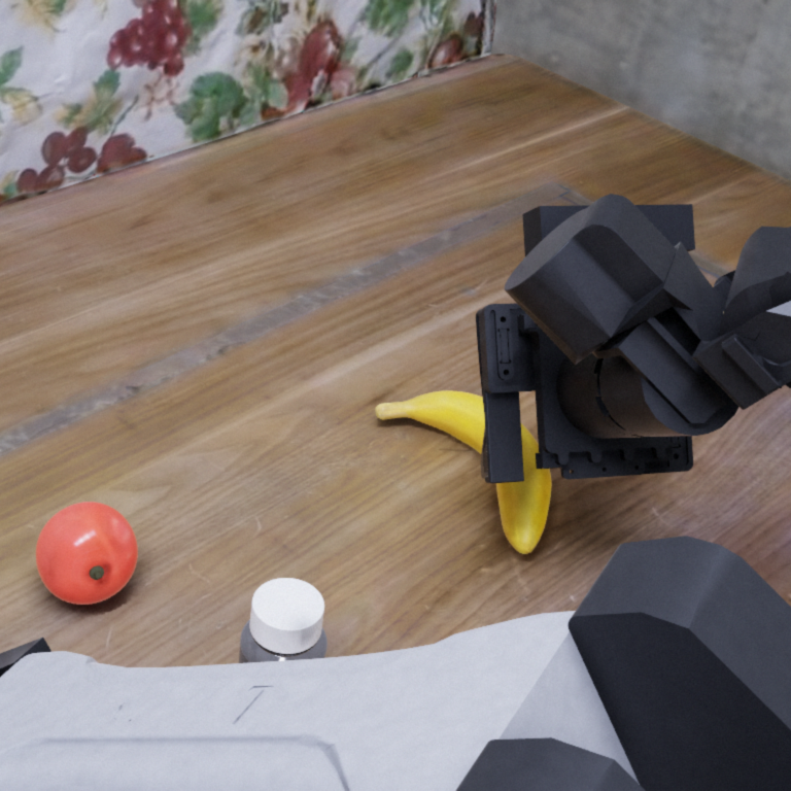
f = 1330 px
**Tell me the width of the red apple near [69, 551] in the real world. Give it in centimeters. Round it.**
about 6 centimeters

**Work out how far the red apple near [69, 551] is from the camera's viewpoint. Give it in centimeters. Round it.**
about 73 centimeters

